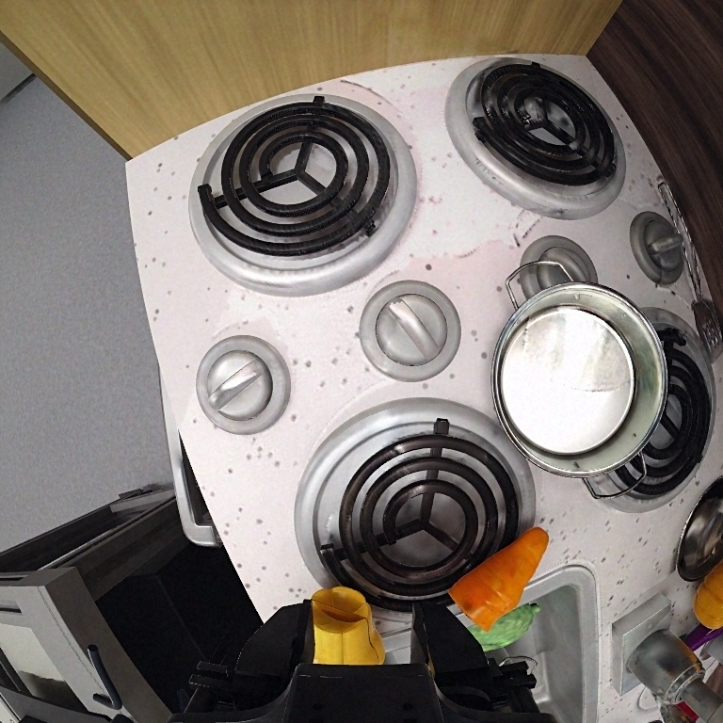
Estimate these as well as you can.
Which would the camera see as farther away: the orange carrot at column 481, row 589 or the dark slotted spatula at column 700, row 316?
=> The dark slotted spatula is further.
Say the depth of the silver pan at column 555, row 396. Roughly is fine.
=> 19cm, roughly.
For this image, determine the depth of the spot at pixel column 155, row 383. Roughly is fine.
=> The spot at pixel column 155, row 383 sits about 76cm away.
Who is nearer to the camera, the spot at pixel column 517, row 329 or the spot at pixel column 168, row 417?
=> The spot at pixel column 517, row 329 is closer.
